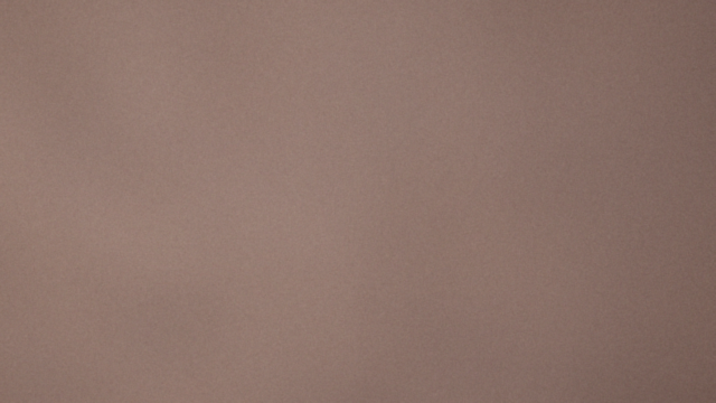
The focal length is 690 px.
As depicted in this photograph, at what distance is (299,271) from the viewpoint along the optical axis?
1.758 ft

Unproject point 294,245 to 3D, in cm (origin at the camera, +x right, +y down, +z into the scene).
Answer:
(-4.8, 3.4, 52.5)

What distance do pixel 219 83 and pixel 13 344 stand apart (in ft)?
1.211

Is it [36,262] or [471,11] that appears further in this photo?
[36,262]

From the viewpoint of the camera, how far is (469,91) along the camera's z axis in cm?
43.5

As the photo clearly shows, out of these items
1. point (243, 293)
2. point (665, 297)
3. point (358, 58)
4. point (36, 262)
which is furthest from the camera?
point (36, 262)

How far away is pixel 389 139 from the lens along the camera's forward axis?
18.26 inches

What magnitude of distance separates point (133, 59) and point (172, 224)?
0.133 m

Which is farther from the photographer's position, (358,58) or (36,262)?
(36,262)

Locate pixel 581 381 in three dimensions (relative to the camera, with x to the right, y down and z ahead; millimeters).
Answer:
(170, 136, 524)

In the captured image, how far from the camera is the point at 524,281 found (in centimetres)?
49.3

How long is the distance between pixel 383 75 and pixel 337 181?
0.087 metres

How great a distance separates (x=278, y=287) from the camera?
21.59 inches

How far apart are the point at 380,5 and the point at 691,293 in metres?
0.284

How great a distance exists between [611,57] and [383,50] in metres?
0.137

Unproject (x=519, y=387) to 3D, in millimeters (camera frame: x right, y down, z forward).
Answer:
(127, 146, 541)

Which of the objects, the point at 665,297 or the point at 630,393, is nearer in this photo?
the point at 665,297

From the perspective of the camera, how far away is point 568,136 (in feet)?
1.424

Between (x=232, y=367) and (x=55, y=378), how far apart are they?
0.644 feet

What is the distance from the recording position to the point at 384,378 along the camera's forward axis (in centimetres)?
56.9

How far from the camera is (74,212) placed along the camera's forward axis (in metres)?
0.560

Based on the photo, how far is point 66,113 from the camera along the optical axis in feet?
1.690

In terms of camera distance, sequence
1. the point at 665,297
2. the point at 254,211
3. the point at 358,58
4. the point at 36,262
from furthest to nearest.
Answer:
the point at 36,262, the point at 254,211, the point at 665,297, the point at 358,58
